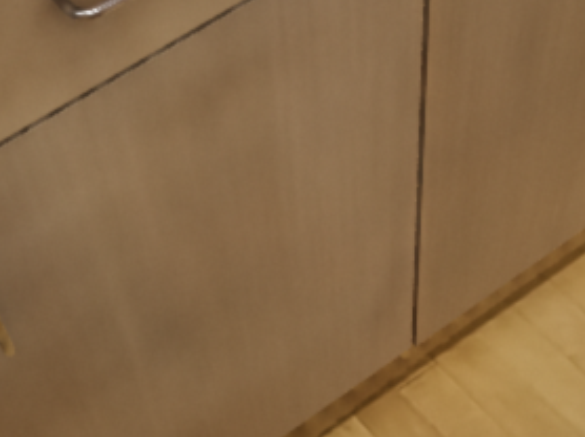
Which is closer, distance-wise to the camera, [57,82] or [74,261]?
[57,82]

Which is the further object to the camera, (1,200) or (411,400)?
(411,400)

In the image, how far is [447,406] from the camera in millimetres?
1294

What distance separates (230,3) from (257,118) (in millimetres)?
112

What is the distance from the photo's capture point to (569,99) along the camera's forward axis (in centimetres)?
110.2

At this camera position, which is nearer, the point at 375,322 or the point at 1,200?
the point at 1,200

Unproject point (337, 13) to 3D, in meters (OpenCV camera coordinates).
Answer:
(0.030, -0.139, 0.812)

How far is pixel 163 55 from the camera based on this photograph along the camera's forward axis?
2.388ft

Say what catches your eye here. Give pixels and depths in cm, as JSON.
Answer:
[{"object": "cabinet door", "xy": [22, 276], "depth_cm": 77.1}]

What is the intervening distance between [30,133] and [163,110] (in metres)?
0.10

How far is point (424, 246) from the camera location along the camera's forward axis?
1.11 metres

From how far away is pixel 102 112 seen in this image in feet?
2.38

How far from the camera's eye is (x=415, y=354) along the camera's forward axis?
1338 mm

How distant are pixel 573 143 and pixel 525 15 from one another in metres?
0.24

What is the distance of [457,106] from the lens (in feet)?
3.23

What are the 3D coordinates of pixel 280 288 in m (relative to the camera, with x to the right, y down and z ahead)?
(-0.010, 0.060, 0.995)

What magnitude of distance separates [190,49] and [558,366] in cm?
73.3

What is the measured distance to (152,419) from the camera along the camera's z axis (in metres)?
1.00
